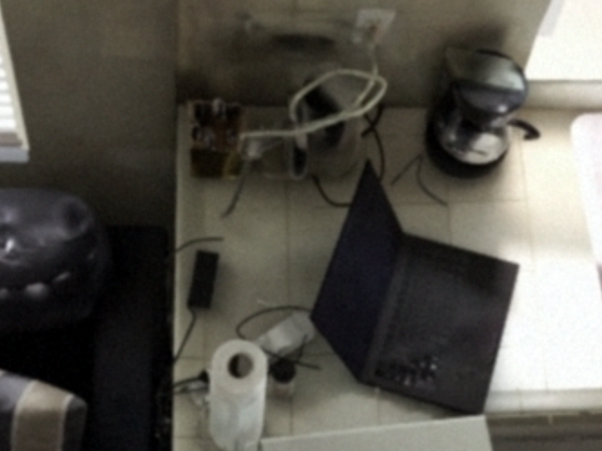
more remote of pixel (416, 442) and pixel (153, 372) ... pixel (153, 372)
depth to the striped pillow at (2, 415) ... 2.63 m
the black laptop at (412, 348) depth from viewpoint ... 2.58 m
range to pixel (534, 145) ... 2.83 m
